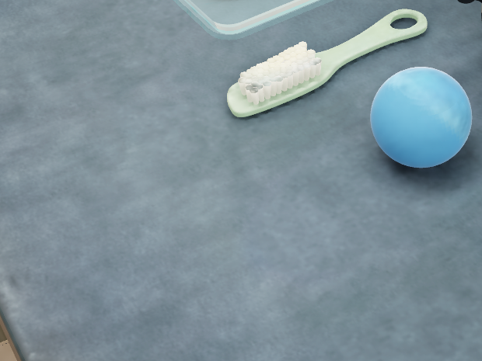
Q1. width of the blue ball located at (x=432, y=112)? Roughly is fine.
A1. 6 cm

